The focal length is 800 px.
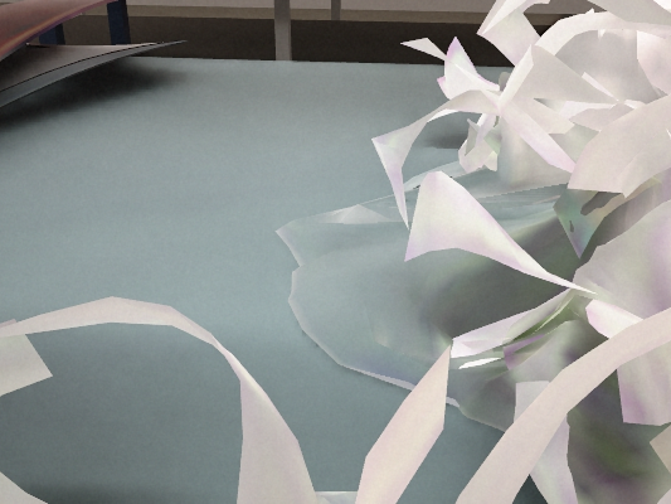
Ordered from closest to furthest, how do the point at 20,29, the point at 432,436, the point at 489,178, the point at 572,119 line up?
the point at 432,436
the point at 572,119
the point at 489,178
the point at 20,29

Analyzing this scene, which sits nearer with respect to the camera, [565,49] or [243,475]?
[243,475]

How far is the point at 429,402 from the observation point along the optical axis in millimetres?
60

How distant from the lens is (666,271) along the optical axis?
14.1 cm

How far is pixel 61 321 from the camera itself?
10.0 cm

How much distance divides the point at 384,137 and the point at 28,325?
0.102 meters

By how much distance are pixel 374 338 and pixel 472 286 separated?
25 mm

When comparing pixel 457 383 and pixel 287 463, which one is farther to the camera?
pixel 457 383

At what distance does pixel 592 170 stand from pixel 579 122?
0.033m

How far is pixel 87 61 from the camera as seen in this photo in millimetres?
329

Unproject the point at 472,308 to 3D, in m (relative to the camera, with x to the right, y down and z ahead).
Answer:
(0.030, 0.012, 0.173)

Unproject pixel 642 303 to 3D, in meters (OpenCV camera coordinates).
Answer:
(0.053, 0.009, 0.139)

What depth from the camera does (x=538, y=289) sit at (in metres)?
0.171

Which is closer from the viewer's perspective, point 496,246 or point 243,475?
point 243,475

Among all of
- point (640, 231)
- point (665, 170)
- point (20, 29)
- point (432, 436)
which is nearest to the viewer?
point (432, 436)

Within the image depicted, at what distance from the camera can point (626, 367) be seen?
0.336ft

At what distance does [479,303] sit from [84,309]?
98 millimetres

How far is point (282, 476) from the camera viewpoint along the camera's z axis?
0.081m

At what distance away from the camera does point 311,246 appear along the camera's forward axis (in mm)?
213

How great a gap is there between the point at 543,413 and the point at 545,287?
0.367 ft

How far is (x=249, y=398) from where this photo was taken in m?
0.087

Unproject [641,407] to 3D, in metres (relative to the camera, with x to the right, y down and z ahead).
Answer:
(0.038, 0.019, 0.100)

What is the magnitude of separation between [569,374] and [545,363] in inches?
3.04
